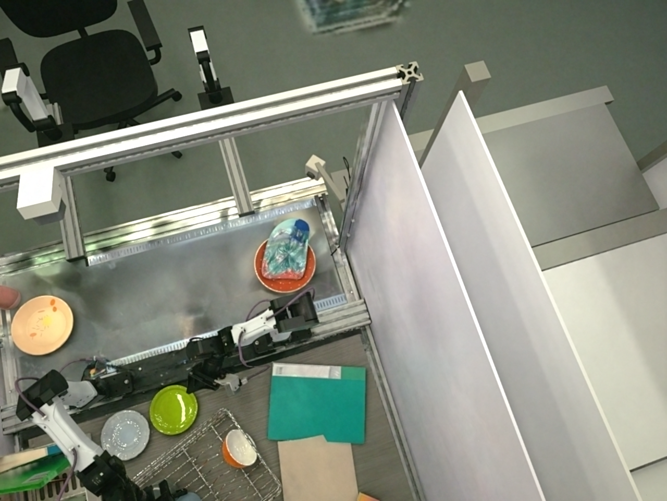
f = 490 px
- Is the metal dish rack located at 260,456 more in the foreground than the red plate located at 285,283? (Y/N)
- Y
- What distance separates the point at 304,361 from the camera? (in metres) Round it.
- 1.7 meters
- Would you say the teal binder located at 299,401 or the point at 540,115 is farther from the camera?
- the point at 540,115
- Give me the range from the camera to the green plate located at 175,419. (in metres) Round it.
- 1.6 meters
